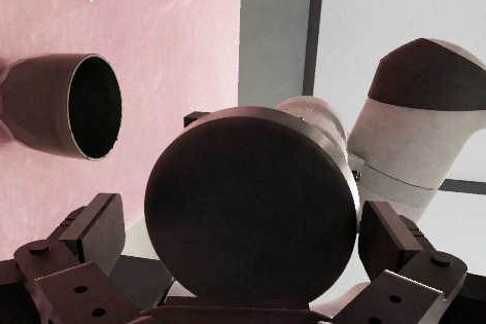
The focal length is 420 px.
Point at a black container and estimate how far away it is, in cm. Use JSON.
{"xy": [78, 97], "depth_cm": 34.0}
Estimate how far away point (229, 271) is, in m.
0.16
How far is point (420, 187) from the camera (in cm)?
36.9
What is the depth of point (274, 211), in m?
0.15
